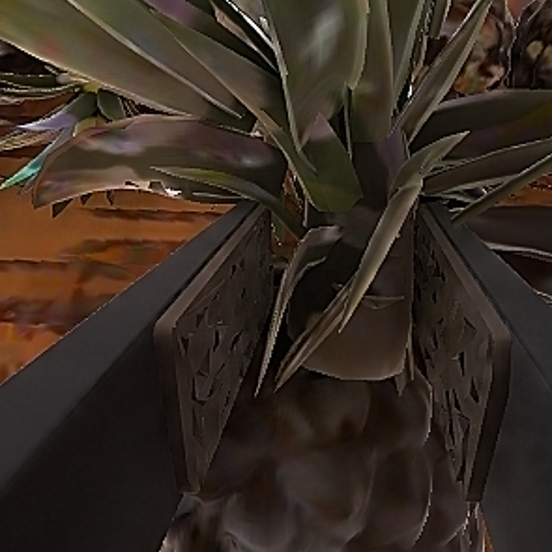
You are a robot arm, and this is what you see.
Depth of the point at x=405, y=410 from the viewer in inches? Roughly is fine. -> 3 in
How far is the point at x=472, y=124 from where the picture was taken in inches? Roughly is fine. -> 3 in
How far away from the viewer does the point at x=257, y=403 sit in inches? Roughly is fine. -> 3 in
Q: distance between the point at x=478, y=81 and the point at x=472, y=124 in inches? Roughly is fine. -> 5 in
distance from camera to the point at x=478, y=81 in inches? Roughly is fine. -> 6 in
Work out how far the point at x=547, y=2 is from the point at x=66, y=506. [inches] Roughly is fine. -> 10 in
